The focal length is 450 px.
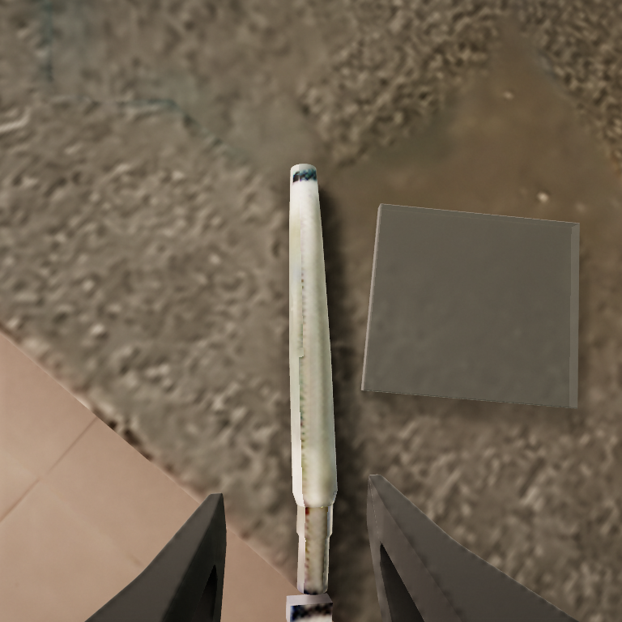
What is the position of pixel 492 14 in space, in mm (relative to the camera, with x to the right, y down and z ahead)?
(67, -109, 165)

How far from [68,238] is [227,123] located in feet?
0.214

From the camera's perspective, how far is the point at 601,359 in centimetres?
14.9

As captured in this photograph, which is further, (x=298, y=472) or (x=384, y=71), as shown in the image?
(x=384, y=71)

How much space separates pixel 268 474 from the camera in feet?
0.456

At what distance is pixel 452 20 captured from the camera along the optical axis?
0.164 metres

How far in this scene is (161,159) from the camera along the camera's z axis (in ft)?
0.499

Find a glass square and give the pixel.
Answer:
[506,290]

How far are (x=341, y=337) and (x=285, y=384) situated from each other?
23 mm

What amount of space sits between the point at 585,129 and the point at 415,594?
16.3cm

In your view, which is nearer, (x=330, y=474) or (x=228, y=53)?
(x=330, y=474)

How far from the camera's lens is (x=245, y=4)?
0.530 ft

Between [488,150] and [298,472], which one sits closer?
[298,472]

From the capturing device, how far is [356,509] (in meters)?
0.139

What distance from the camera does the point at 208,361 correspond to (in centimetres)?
14.3

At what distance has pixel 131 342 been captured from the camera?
143mm

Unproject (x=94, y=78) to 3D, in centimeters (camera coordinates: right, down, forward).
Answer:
(-7.5, -8.0, 15.5)

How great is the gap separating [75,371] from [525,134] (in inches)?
6.73
